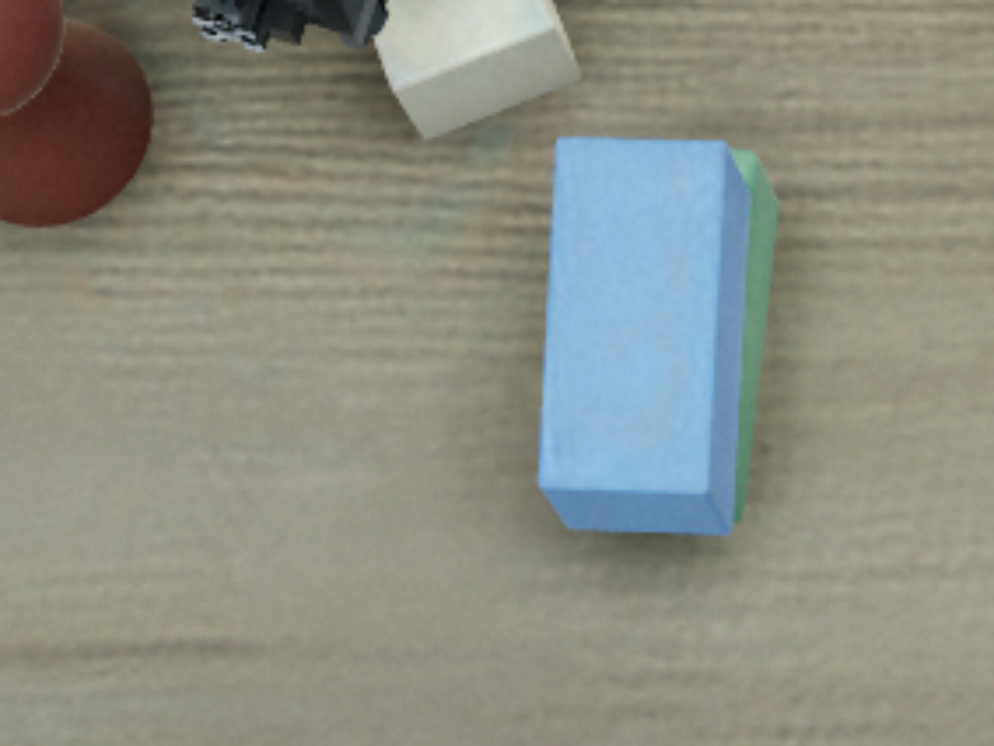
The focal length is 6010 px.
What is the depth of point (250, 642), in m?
1.013
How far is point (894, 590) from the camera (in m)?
0.999
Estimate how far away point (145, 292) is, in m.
1.038
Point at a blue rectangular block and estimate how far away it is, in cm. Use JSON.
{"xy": [635, 443], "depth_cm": 95.4}
